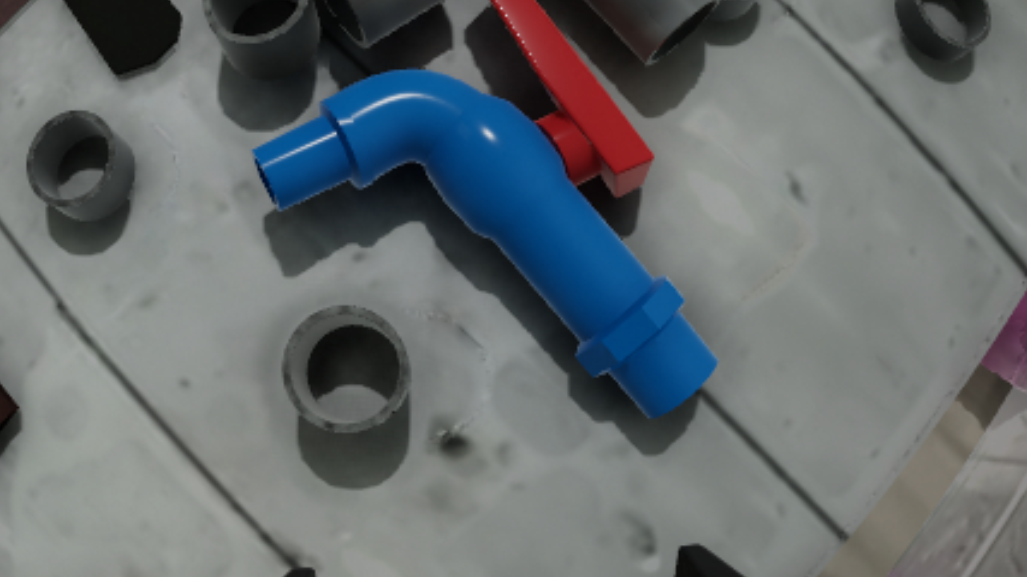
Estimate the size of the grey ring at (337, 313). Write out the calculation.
Physical span ≈ 2.5 cm
Edges: (288, 397), (401, 341)
Span in the image = √((401 − 288)² + (397 − 341)²) = 126 px
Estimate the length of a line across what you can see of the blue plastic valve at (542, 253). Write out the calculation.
Physical span ≈ 9.2 cm
Edges: (381, 74), (678, 403)
Span in the image = √((678 − 381)² + (403 − 74)²) = 443 px
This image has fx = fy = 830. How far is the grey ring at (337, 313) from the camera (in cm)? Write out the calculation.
Distance = focal length × physical span / span in the image = 830 × 2.5 / 126 = 16.5 cm
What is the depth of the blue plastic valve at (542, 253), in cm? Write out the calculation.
Distance = focal length × physical span / span in the image = 830 × 9.2 / 443 = 17.2 cm
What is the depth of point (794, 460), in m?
0.186
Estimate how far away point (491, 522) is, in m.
0.180
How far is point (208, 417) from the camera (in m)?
0.179
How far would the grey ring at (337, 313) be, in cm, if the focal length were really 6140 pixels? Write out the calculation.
Distance = focal length × physical span / span in the image = 6140 × 2.5 / 126 = 121.8 cm
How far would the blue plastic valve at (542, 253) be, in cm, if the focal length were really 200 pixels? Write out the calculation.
Distance = focal length × physical span / span in the image = 200 × 9.2 / 443 = 4.2 cm
